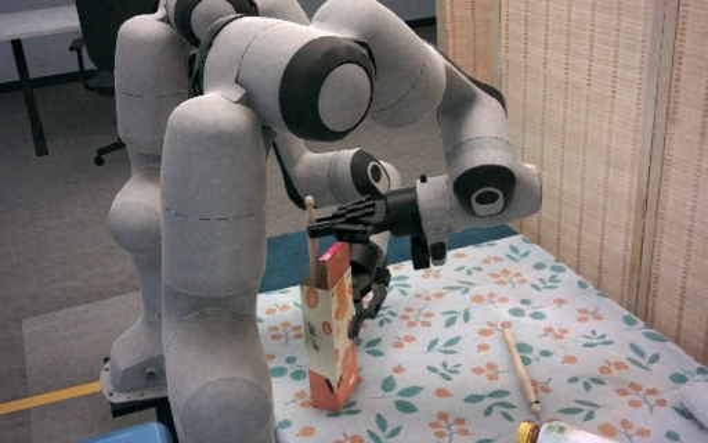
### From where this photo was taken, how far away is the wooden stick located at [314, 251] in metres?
About 1.27 m.

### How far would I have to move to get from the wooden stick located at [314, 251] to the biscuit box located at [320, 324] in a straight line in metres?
~0.12 m

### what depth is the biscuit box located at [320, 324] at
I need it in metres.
1.30 m, roughly.

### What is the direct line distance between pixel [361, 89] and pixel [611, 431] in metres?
Approximately 0.77 m.

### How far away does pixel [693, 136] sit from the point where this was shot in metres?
About 1.51 m from the camera.

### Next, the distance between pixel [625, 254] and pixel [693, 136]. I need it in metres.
They're about 0.33 m apart.

